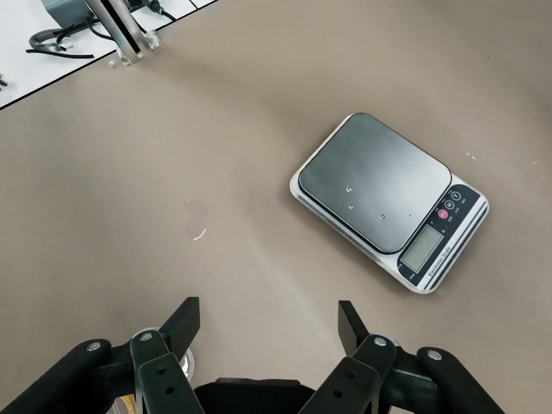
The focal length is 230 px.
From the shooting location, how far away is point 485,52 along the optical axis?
0.358 meters

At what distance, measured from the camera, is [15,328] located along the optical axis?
267 mm

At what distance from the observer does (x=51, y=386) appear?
0.235 ft

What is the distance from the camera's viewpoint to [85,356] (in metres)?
0.085

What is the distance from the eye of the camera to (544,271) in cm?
26.9

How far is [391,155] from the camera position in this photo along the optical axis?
0.279 m

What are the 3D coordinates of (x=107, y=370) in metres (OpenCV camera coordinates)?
(-0.067, 0.065, 0.088)

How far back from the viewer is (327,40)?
37.3 centimetres

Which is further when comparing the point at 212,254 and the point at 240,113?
the point at 240,113

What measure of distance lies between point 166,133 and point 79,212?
0.157m

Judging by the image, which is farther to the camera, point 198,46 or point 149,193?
point 198,46

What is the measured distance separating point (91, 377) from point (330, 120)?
0.345m

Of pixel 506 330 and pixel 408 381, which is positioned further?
pixel 506 330

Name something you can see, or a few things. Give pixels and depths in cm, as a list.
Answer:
- electronic balance (388,204): 26.2 cm

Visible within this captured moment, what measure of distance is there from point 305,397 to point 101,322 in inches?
11.88

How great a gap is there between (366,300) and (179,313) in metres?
0.221

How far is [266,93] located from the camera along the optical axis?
348mm

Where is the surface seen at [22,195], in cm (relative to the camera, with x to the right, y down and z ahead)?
(-35.1, -1.5, 31.4)
